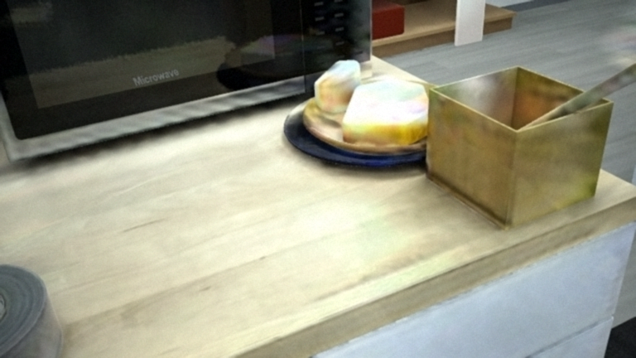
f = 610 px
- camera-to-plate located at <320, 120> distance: 0.82 m
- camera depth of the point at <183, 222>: 0.66 m
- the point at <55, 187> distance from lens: 0.74 m
